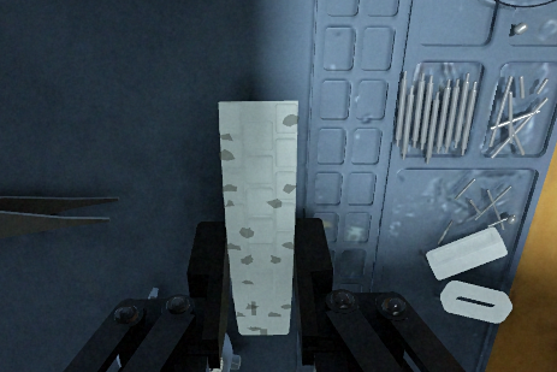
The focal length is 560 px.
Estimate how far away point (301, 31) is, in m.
0.13
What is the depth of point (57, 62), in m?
0.13
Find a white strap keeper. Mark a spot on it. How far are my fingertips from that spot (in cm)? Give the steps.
Where the fingertips would meet: pixel (260, 242), depth ~ 14.2 cm
White strap keeper: pixel (496, 317), depth ~ 16.6 cm
Ahead = object depth - fingertip depth = 16.6 - 14.2 = 2.4 cm
Right of the fingertips ~ 7.0 cm
Down from the fingertips ~ 2.6 cm
Total distance = sqrt(ahead**2 + right**2 + down**2) = sqrt(2.4**2 + 7.0**2 + 2.6**2) = 7.8 cm
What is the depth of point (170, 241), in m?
0.16
